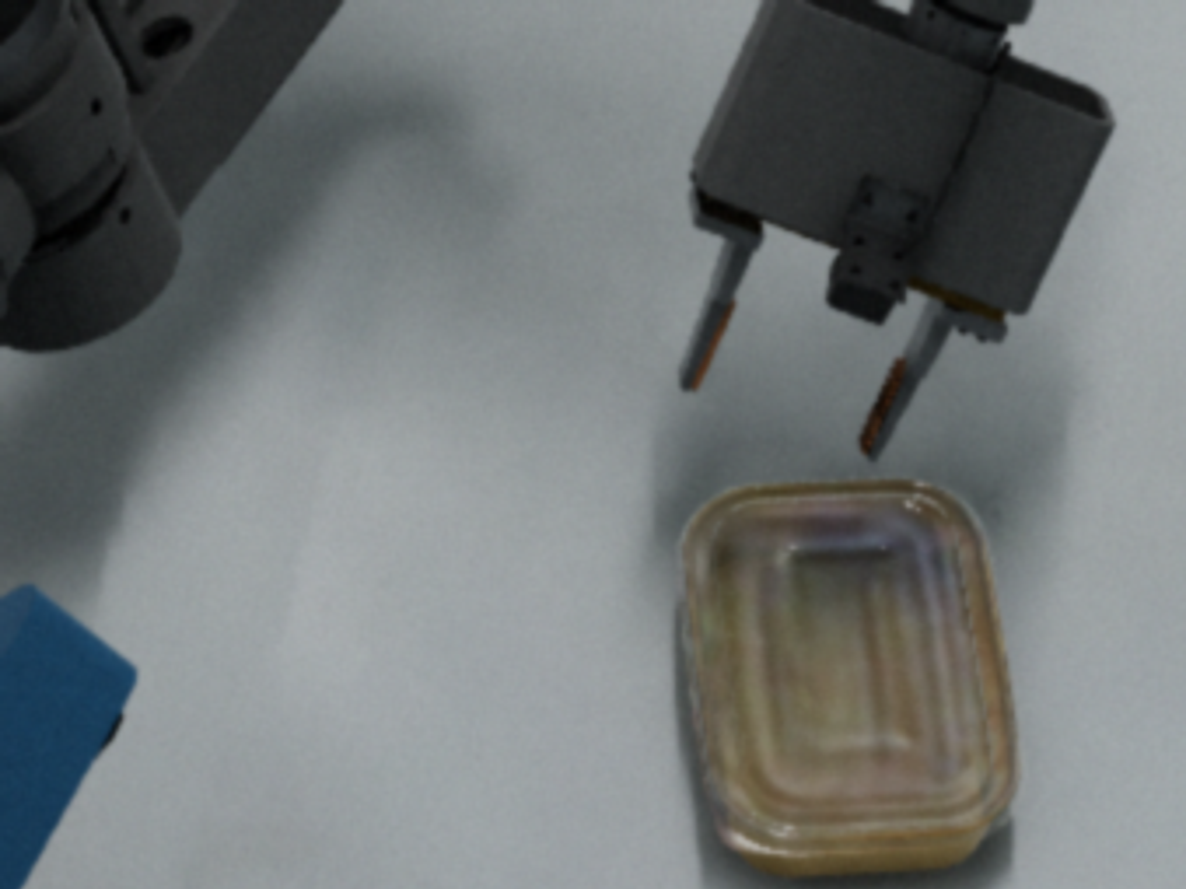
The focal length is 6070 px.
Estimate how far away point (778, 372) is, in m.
2.46
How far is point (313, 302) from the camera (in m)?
2.44
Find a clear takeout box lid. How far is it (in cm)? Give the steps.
Pixel: (834, 715)
Edge pixels: (689, 685), (1007, 645)
Size in pixels = √((1007 - 689)² + (685 - 645)²) = 321 px
True size ≈ 12.5 cm
Depth = focal length · true size / size in pixels = 6070 · 12.5 / 321 = 236.4 cm
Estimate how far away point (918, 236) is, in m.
2.28
